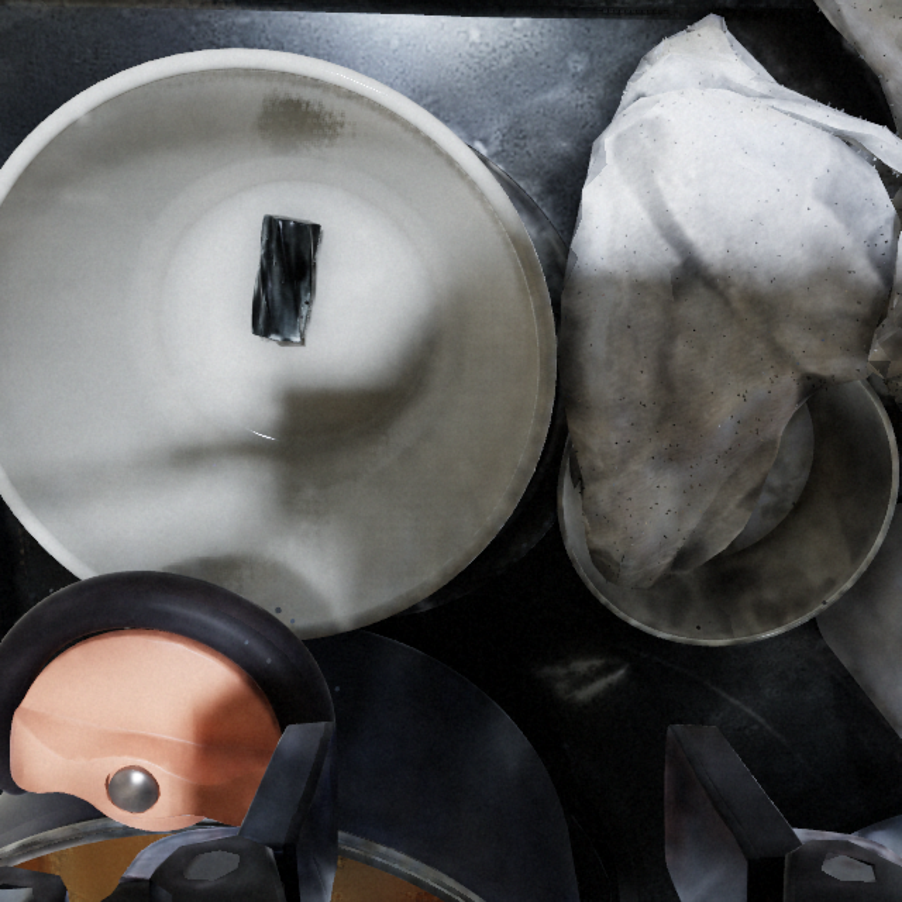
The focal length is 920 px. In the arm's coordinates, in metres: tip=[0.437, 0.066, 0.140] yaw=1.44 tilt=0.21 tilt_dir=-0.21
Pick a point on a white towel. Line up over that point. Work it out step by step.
White towel: pixel (703, 262)
Going straight down, the gripper lands at: (485, 491)
Gap right in the picture ≈ 0.063 m
Gap up in the picture ≈ 0.062 m
Picture right, in the arm's axes = (cos(yaw), sin(yaw)) = (cos(1.44), sin(1.44)) = (0.130, 0.991)
Picture up, in the arm's axes = (-sin(yaw), cos(yaw)) = (-0.991, 0.130)
Move = gap right × picture right + gap up × picture up = 0.063 × (0.130, 0.991) + 0.062 × (-0.991, 0.130) = (-0.053, 0.070) m
Goal = tip + move = (0.437, 0.066) + (-0.053, 0.070) = (0.384, 0.136) m
Length of the move = √((-0.053)² + 0.070²) = 0.088 m
Lined up before the move (within 0.02 m)? 0.088 ≥ 0.02, so no
